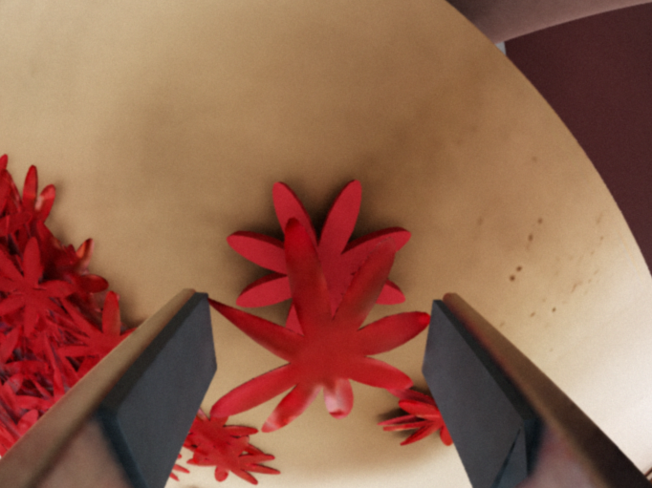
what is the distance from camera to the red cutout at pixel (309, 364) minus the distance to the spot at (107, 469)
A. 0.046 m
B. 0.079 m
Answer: A.
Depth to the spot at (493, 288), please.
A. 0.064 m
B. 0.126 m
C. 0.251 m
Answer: B.
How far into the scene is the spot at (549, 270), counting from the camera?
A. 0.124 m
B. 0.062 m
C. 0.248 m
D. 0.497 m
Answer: A.
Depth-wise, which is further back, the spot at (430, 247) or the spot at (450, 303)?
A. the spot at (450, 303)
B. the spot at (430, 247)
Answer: B.
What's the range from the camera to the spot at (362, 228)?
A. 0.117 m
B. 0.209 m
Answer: A.
